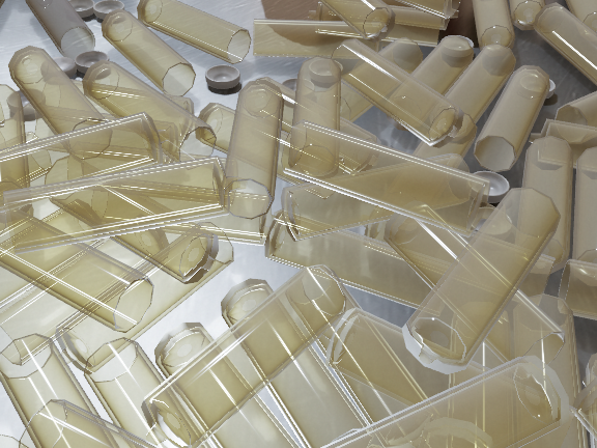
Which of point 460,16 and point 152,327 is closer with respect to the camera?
point 152,327

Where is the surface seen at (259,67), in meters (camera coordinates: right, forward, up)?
(-0.015, 0.305, 0.060)

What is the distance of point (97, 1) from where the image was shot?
0.345 m

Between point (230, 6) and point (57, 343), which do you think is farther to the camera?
point (230, 6)

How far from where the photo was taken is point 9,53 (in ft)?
1.012

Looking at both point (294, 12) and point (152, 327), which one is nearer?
point (152, 327)

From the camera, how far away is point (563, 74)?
12.14 inches

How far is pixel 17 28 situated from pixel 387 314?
20.8cm

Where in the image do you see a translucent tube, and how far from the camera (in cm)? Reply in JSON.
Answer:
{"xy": [392, 84], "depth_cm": 24.5}

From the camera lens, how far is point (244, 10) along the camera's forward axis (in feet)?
1.122

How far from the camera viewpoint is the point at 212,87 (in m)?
0.292

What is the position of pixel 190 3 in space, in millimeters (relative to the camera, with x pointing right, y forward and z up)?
(-47, 346, 96)

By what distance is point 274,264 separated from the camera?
0.730 feet

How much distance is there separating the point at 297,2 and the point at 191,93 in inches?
3.43

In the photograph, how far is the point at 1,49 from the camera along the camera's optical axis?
0.311 metres

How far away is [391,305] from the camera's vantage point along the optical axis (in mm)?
212

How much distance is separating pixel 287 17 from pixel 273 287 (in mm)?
162

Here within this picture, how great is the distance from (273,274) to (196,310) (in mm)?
24
